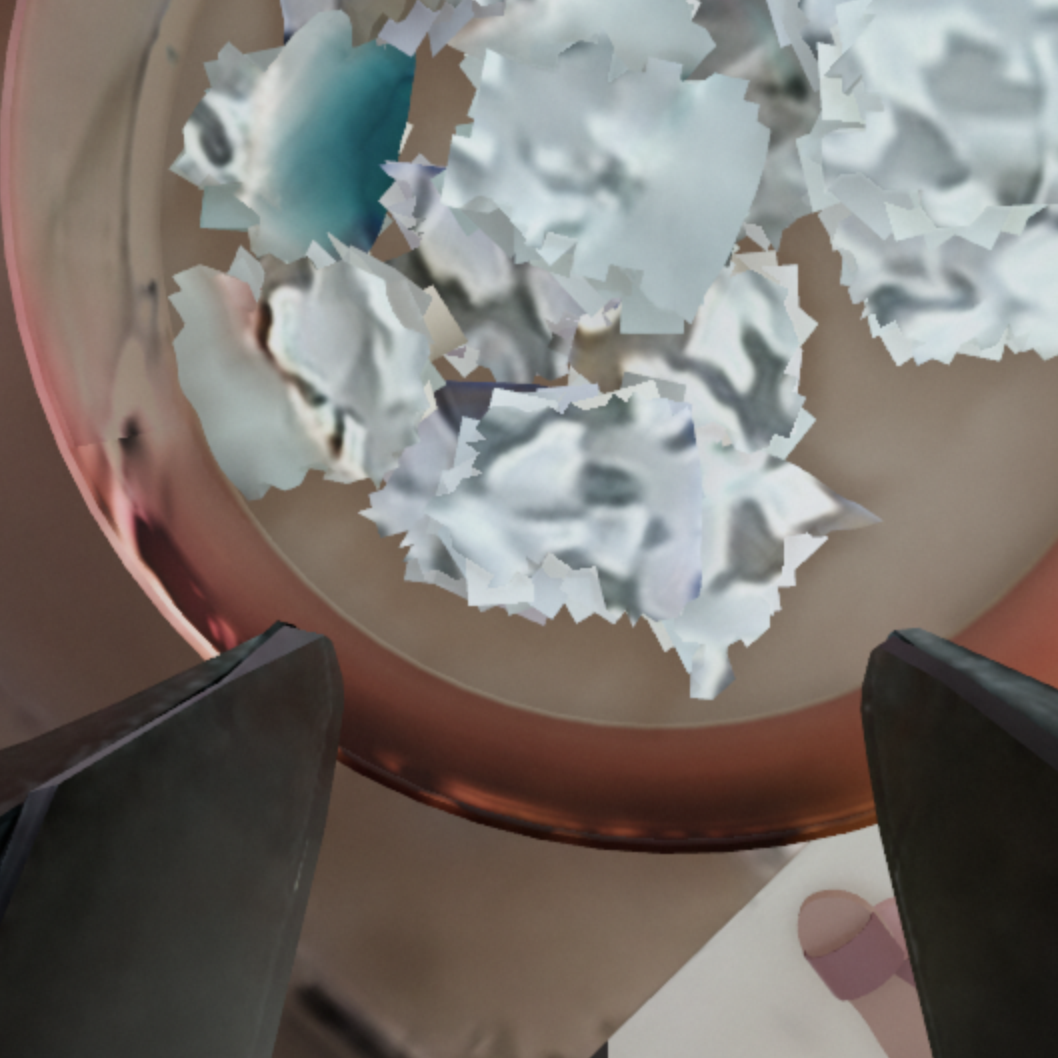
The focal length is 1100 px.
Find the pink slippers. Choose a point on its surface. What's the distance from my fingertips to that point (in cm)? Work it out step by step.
Where the fingertips would meet: pixel (592, 619), depth ≈ 10.7 cm
Pink slippers: pixel (837, 927), depth ≈ 110.7 cm
Ahead = object depth - fingertip depth = 110.7 - 10.7 = 100.0 cm
Right of the fingertips ≈ 24.0 cm
Down from the fingertips ≈ 42.0 cm
Total distance = √(ahead² + right² + down²) = √(100.0² + 24.0² + 42.0²) = 111.1 cm
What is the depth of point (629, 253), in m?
0.25
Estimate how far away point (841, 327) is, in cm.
30.2
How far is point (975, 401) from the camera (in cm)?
30.5
